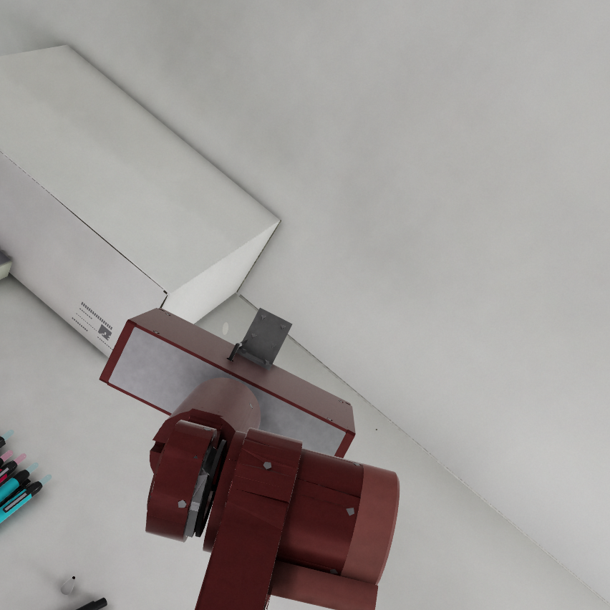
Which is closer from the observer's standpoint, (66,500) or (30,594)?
(30,594)

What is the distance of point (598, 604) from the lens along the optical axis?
83.6 centimetres

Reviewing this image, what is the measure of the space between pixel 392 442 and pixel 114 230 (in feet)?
1.329

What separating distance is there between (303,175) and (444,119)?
6.68 inches

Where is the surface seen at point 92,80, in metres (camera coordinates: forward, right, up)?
(0.835, -0.242, 0.255)

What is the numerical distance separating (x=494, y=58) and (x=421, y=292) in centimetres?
25.1

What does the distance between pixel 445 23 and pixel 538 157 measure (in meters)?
0.148

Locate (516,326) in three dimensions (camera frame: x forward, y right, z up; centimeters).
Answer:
(75.3, 22.1, -2.2)

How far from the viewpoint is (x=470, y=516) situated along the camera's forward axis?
83.3 centimetres

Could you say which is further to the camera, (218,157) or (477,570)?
(218,157)

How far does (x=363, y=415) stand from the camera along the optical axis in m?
0.862

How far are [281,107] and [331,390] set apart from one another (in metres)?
0.330

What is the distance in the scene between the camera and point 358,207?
0.779 m

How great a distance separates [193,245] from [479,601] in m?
0.475

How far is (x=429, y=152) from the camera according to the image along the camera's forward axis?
2.358 ft

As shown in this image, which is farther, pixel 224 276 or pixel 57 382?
pixel 224 276

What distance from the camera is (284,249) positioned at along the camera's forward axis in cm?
84.5

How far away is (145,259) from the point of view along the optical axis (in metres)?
0.675

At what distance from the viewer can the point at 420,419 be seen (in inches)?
33.76

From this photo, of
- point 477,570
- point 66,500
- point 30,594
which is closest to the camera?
point 30,594

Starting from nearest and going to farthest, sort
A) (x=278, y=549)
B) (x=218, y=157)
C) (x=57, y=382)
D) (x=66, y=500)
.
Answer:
(x=278, y=549)
(x=66, y=500)
(x=57, y=382)
(x=218, y=157)

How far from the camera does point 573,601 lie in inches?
32.30

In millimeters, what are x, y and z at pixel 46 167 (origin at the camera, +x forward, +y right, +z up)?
(695, -245, 130)
